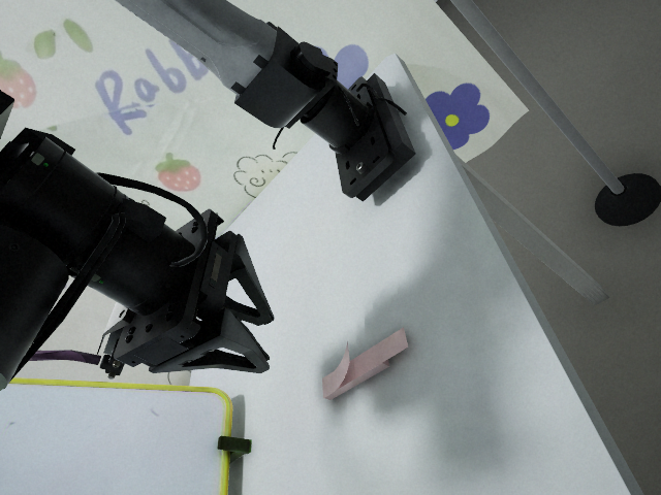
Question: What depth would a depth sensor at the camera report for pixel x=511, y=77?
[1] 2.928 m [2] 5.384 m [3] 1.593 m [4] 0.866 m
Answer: 3

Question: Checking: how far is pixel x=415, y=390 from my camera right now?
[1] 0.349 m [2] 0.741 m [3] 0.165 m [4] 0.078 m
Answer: 1

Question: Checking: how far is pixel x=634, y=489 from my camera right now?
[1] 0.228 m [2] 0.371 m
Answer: 1

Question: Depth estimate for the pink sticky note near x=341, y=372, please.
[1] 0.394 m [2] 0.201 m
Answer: 1

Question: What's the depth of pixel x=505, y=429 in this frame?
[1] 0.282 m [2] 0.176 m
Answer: 1

